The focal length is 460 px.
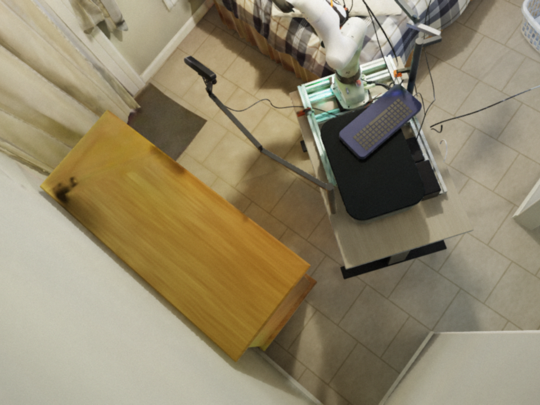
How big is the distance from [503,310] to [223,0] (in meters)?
2.591

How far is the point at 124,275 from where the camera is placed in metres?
2.140

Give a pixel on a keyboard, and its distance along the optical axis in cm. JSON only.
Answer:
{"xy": [401, 108], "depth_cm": 211.6}

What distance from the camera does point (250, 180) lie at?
3.169 m

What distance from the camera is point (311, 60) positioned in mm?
2819

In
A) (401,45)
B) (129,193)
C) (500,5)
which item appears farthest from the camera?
(500,5)

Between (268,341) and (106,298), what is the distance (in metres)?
1.337

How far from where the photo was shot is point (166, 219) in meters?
2.256

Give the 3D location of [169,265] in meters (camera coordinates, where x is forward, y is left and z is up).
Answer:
(2.190, 0.471, -0.297)

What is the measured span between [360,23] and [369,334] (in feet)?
5.726

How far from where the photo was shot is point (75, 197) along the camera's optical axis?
237.7cm

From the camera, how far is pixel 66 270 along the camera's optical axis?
1622 millimetres

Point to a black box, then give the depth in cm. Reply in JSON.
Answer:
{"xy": [361, 188], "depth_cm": 206.8}

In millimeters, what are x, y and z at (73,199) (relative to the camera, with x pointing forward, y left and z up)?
(2375, 993, 16)

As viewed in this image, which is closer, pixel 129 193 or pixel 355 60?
pixel 355 60

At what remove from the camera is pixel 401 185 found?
204.0cm

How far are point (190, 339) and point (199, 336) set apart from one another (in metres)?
0.159

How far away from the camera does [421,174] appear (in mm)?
2131
